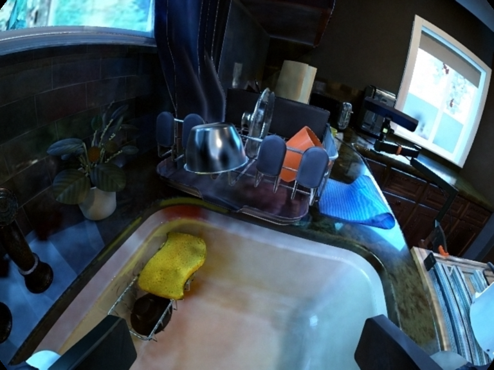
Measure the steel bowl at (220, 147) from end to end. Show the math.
Actual span ≈ 7.4 cm
Edge pixels: (185, 150), (243, 145)
Apparent span = √((243 - 185)² + (150 - 145)²) = 58 px
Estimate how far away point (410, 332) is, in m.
0.17
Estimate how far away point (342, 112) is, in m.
1.06
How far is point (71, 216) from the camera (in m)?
0.25
